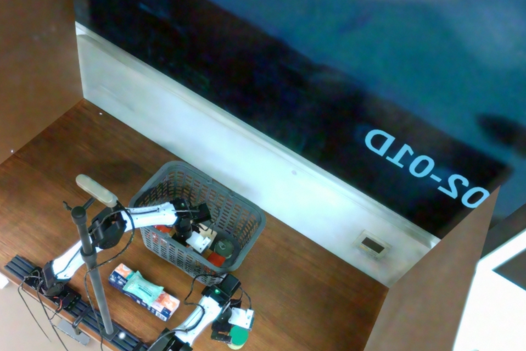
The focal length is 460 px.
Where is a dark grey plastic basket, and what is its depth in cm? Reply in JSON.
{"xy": [229, 268], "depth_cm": 152.5}
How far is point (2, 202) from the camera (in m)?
1.774
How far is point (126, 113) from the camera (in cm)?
204.7
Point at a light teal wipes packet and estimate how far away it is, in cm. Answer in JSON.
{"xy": [144, 285], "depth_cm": 161.8}
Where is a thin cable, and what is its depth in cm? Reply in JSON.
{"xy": [90, 300], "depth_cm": 128.5}
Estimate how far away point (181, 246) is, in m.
1.539
